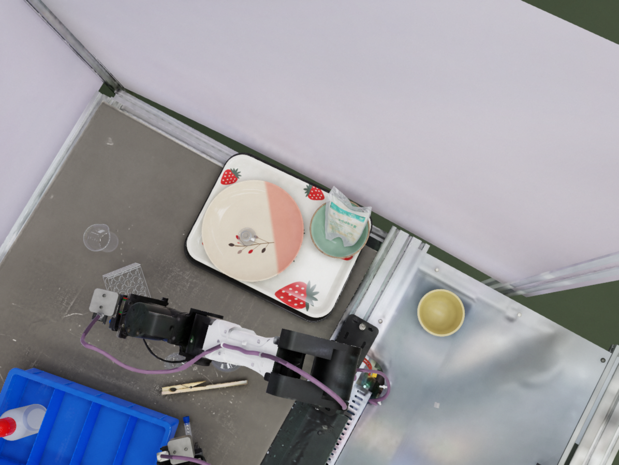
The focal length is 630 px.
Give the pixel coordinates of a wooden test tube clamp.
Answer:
(166, 392)

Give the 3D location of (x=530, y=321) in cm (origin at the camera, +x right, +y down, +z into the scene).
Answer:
(45.4, 18.2, 128.4)

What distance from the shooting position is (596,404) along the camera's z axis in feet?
4.107

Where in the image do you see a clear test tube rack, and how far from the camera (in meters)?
[135,284], 1.310 meters

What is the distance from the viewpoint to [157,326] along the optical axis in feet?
3.278

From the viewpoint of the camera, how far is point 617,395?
1257mm

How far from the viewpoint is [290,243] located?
1.322m

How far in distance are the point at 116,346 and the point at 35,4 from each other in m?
0.684

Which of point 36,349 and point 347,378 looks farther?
point 36,349

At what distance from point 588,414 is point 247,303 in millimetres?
723

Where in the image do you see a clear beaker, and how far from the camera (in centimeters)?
[108, 243], 129.1 centimeters

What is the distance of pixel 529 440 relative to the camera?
1.249m

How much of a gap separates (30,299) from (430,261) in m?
0.861

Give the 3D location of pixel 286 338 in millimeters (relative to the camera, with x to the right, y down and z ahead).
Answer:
(-32, 146, 863)

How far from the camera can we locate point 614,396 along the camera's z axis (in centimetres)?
124.9

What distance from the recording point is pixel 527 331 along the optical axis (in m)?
1.281

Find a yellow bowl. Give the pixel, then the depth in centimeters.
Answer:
(437,304), 129.7 centimeters

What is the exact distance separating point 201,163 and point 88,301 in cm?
38.2

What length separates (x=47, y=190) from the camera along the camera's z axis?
1389mm

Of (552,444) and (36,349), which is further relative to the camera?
(36,349)

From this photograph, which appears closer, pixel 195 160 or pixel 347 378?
pixel 347 378
